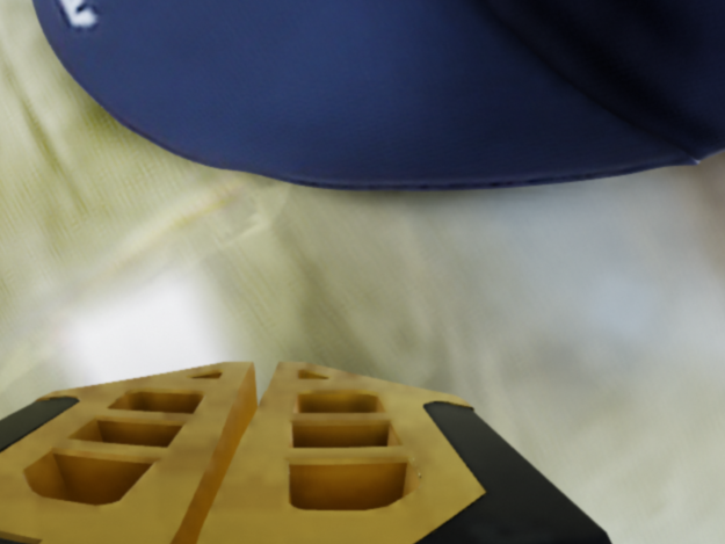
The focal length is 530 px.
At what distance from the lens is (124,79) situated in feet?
0.34

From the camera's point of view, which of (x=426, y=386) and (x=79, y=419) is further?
(x=426, y=386)

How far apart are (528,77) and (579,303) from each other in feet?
0.22

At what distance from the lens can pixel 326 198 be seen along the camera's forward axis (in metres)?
0.12

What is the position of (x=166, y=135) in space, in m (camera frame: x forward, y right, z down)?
(0.114, -0.045, -0.032)

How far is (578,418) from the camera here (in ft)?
0.45

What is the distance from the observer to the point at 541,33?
0.264ft

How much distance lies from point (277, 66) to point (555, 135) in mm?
57

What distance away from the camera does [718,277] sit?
0.13 m

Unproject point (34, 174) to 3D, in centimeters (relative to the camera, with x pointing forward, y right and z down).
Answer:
(11.9, -8.7, -2.5)

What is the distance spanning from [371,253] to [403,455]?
8.4cm

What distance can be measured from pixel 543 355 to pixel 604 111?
0.222 feet

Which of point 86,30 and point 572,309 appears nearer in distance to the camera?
point 86,30

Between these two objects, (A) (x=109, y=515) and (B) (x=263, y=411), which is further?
(B) (x=263, y=411)

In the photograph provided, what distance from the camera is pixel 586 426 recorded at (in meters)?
0.14

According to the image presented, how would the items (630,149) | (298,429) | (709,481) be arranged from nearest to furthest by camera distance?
(298,429), (630,149), (709,481)

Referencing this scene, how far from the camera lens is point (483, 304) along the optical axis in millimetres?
130

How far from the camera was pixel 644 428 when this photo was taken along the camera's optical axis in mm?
139

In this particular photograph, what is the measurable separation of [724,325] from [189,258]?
156 millimetres

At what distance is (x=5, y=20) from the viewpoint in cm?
11.3

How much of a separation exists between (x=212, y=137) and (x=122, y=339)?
2.26 inches

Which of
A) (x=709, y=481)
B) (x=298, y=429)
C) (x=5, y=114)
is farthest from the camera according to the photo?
(x=709, y=481)

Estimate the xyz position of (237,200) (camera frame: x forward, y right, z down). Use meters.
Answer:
(0.124, -0.030, -0.017)
